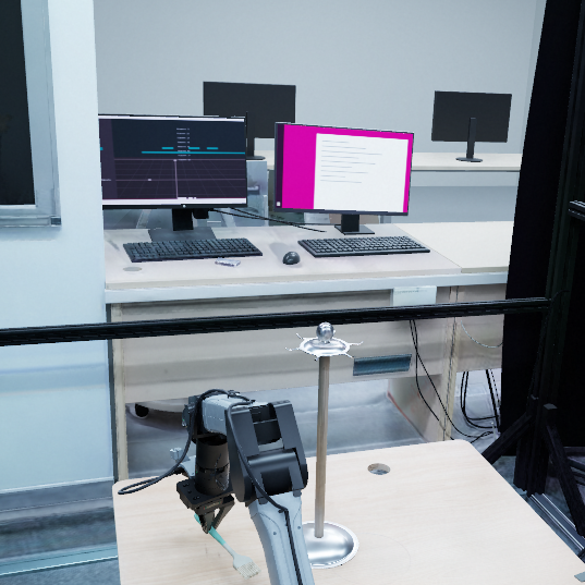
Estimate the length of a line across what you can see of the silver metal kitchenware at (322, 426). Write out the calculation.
Actual span ≈ 44.2 cm
Opposite edges: (318, 569), (325, 322)
Apparent span = √((325 − 318)² + (569 − 322)²) = 247 px
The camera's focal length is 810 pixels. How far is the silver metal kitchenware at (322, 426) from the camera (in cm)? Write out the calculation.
Depth = focal length × actual span / apparent span = 810 × 44.2 / 247 = 144.9 cm
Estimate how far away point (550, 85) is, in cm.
248.7
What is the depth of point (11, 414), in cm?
247.8
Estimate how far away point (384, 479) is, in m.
1.715
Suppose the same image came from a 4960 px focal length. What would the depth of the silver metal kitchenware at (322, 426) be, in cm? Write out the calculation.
Depth = focal length × actual span / apparent span = 4960 × 44.2 / 247 = 887.6 cm
